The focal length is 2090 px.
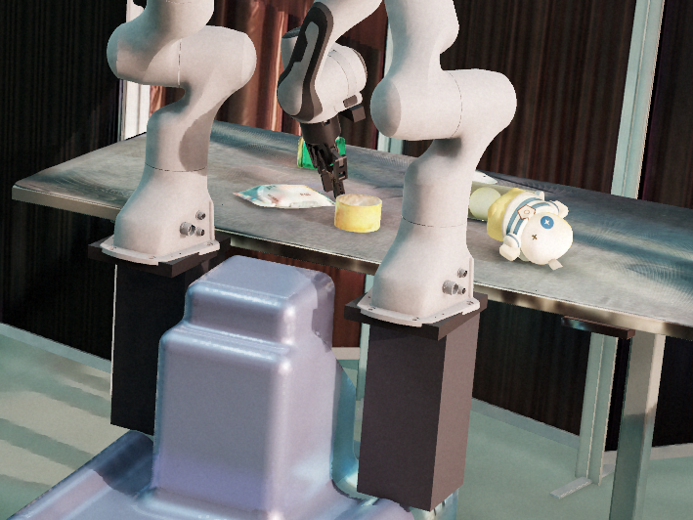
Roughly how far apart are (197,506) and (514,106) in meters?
0.85

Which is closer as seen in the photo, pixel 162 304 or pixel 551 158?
pixel 162 304

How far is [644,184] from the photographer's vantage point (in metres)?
4.47

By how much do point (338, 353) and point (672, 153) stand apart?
101.8 centimetres

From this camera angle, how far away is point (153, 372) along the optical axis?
373.1 centimetres

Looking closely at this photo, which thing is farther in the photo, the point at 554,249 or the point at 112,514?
the point at 554,249

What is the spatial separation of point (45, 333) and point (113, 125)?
0.58m

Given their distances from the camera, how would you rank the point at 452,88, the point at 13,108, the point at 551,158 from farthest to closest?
the point at 13,108 → the point at 551,158 → the point at 452,88

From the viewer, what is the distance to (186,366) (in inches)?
135.39

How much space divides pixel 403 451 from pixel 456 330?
0.23 metres

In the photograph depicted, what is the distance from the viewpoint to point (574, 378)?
4675mm

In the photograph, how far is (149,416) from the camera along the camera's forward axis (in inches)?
148.02

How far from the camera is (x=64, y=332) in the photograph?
5.02 metres

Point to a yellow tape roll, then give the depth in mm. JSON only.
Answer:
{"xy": [349, 215], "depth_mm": 3888}

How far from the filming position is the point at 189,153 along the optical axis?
3.63m

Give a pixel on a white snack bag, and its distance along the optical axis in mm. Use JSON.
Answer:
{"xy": [275, 193], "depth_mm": 4016}

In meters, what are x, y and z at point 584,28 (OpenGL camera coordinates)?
(0.510, 0.494, -4.479)

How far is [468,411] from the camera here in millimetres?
3614

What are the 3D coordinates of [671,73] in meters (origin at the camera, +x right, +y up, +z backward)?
(0.683, 0.390, -4.391)
